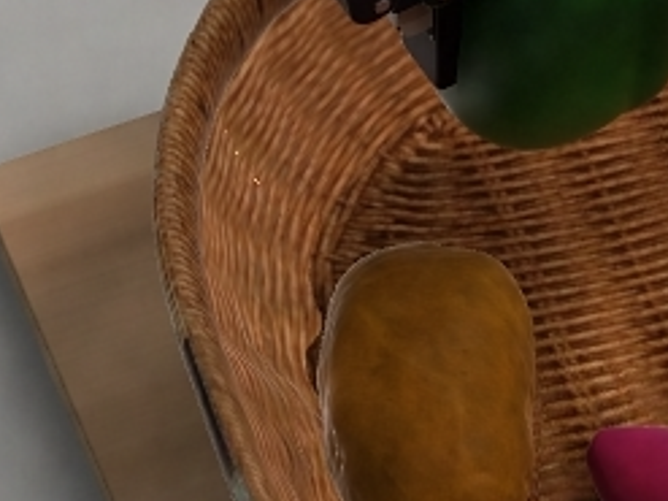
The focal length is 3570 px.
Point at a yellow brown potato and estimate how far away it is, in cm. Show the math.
Pixel: (452, 480)
Endpoints: (319, 400), (532, 400)
Apparent span = 532 − 319 = 213 px
Physical span ≈ 5.7 cm
Distance from the camera = focal length × physical span / apparent span = 3570 × 5.7 / 213 = 95.5 cm
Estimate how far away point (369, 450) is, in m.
0.93
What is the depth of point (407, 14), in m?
0.92
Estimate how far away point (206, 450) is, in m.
0.99
